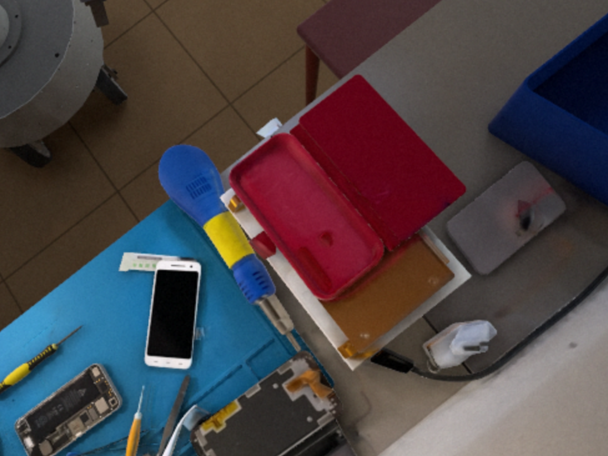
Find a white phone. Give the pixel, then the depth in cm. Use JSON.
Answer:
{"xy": [172, 342], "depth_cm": 51.1}

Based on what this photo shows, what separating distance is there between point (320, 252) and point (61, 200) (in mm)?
1232

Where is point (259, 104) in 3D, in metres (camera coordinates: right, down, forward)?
(-0.142, -0.389, 1.380)

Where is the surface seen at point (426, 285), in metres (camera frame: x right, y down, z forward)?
(0.116, 0.055, 0.425)

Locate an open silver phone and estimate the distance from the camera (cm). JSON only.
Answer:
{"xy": [84, 390], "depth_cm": 50.9}

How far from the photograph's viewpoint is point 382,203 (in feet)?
1.416

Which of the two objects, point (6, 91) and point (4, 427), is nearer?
point (4, 427)

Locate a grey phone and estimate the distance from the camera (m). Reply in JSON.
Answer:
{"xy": [493, 223], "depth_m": 0.508}

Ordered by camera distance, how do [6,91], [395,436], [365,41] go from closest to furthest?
1. [395,436]
2. [365,41]
3. [6,91]

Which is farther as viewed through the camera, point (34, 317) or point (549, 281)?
point (34, 317)

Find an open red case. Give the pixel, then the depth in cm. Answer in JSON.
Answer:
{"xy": [315, 195], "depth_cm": 44.5}

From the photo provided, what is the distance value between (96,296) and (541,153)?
549 millimetres

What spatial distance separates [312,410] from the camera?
46.8 centimetres

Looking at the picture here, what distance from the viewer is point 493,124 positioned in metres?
0.518

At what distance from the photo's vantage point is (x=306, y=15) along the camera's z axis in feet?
4.664

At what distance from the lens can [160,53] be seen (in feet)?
4.723

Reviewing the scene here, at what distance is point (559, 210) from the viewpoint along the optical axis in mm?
505

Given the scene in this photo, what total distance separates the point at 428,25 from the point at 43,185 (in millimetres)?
1302

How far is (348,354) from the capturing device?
0.425m

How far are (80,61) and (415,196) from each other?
107.3 centimetres

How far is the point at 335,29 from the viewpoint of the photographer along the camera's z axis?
0.923m
